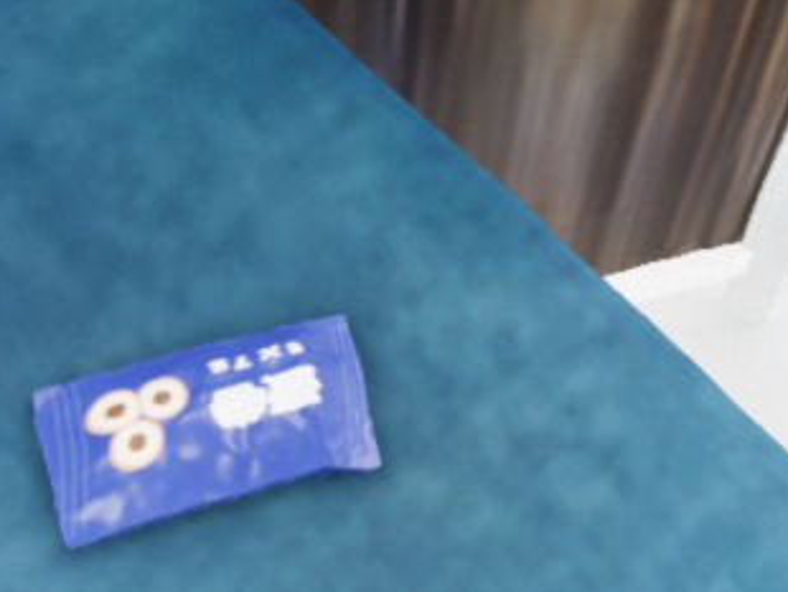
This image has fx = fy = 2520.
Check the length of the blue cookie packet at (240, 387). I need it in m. about 0.123 m
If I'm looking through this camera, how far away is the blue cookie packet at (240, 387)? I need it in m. about 0.937 m
